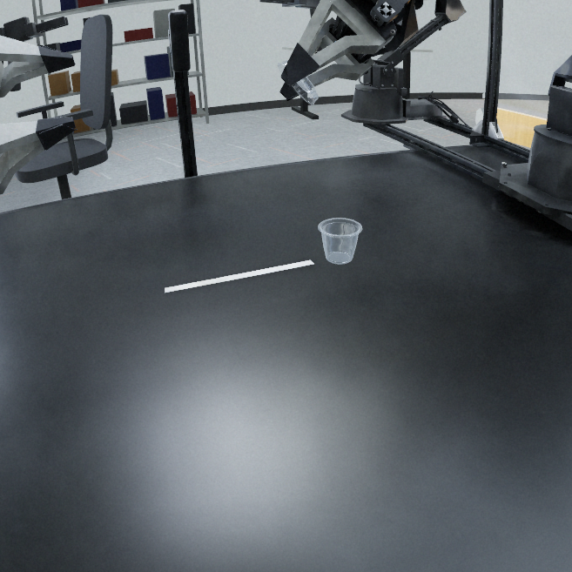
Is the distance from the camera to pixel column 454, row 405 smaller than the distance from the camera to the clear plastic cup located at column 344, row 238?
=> Yes
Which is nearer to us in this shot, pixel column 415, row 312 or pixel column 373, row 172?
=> Pixel column 415, row 312
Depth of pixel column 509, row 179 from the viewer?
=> 22.2 in
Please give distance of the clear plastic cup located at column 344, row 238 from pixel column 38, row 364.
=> 11.5 in
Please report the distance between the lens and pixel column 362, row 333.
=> 14.2 in
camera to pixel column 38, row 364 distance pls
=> 13.0 in
